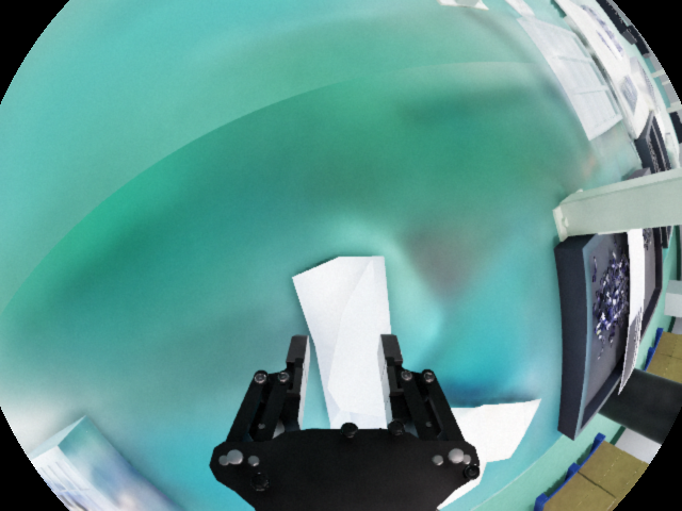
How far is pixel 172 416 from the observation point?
152mm

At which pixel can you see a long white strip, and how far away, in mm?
(631,237), 190 mm

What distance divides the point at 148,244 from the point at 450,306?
231 mm

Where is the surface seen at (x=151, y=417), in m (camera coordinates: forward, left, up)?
(0.149, 0.165, -0.142)

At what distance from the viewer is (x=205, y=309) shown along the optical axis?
0.516ft

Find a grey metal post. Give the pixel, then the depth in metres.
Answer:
(603, 213), 0.149 metres

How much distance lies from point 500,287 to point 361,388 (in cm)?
14.3

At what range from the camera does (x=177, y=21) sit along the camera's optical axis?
14.1 centimetres

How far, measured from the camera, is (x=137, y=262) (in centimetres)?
14.8

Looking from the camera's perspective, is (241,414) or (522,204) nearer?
(241,414)

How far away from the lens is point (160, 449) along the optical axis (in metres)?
0.149

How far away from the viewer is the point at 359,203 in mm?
172

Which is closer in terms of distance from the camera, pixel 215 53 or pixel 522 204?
pixel 215 53

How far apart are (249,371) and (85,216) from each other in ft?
0.623

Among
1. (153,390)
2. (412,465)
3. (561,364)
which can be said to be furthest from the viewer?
(561,364)

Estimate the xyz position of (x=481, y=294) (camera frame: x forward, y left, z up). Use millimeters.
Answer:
(189, -115, -32)

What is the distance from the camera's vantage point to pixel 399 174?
175 mm

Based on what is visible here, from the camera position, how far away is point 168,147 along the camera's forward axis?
0.149m

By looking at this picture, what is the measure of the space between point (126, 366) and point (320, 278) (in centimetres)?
18.3
